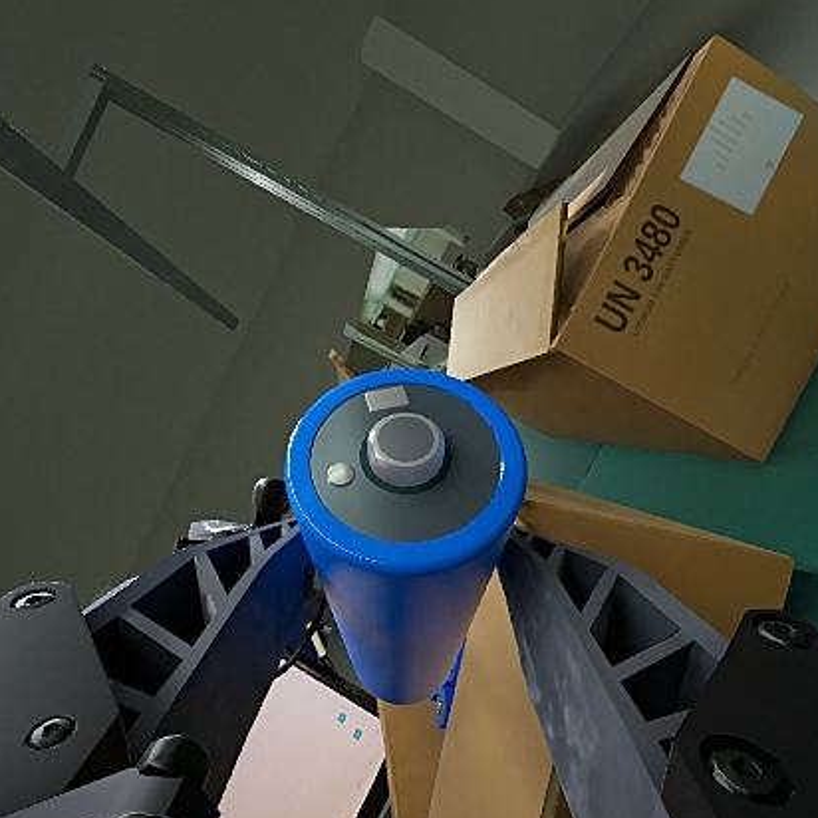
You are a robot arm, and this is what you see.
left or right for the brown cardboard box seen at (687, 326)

Right.

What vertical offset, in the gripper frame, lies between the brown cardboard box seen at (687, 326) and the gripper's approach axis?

Up: 1.8 centimetres.

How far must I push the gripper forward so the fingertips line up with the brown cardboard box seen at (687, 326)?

35.3 centimetres.

